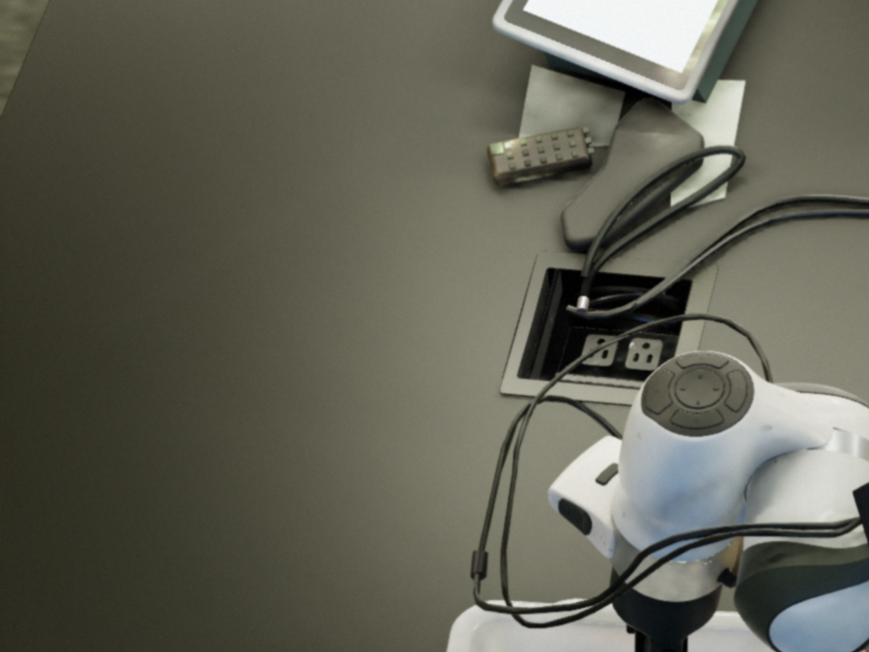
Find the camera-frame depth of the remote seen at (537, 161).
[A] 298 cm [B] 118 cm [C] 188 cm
A
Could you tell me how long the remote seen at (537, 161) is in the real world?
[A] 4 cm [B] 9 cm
B
